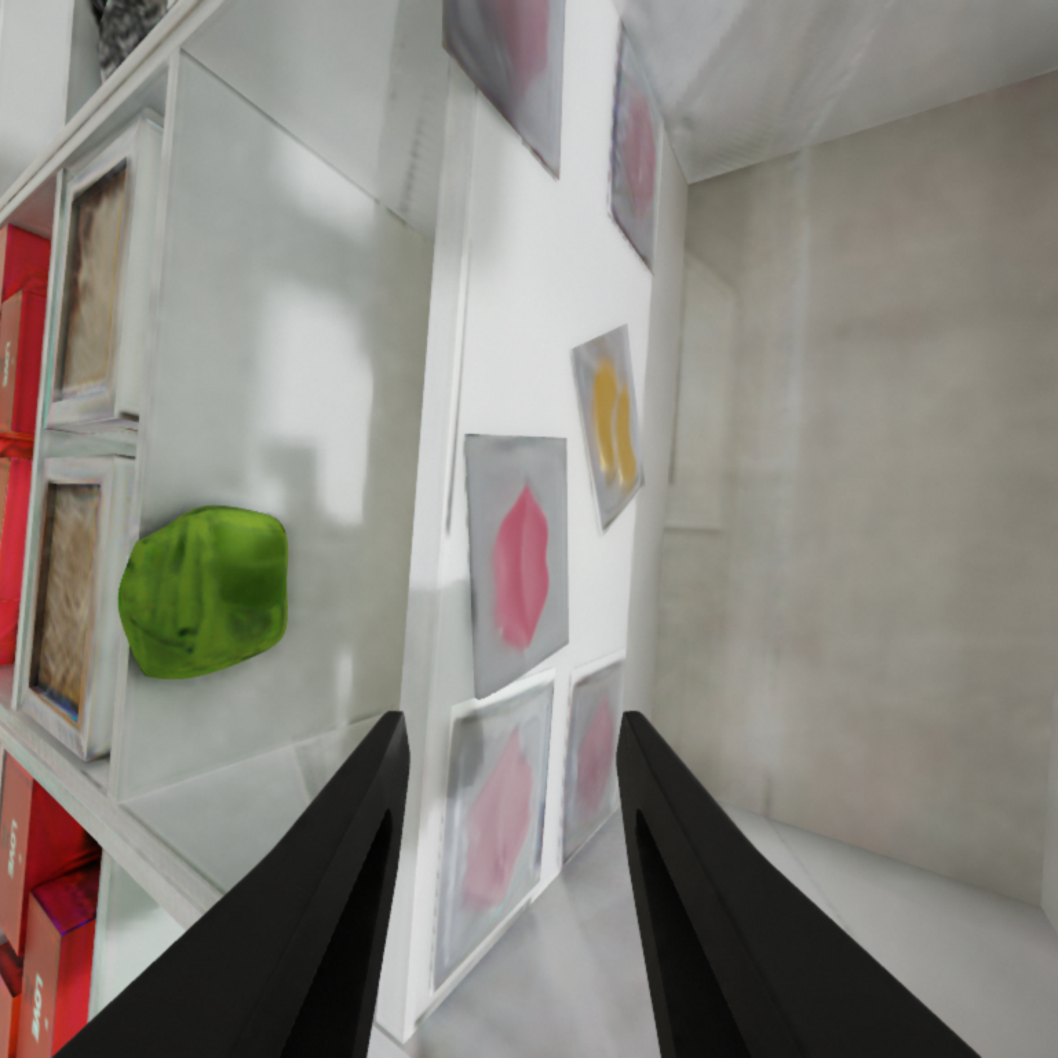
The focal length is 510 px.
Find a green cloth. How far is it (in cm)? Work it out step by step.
Position in the image: (201, 612)
Edges: (203, 505), (203, 674)
Apparent size = 674 - 505 = 169 px
Physical size: about 11.3 cm
Depth = focal length * physical size / apparent size = 510 * 11.3 / 169 = 34.1 cm
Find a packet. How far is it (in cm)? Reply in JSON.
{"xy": [498, 33], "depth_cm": 19.2}
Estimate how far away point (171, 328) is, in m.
0.33
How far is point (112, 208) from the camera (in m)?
0.41
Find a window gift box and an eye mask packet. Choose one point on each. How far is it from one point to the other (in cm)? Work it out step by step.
Window gift box: at (44, 639), depth: about 44.5 cm
Eye mask packet: at (608, 387), depth: about 29.5 cm
Difference in the image plane: about 50.0 cm
Depth difference = 44.5 - 29.5 = 15.0 cm
Straight-line distance = sqrt(difference in the image plane^2 + depth difference^2) = sqrt(50.0^2 + 15.0^2) = 52.2 cm
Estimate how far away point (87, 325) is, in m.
0.43
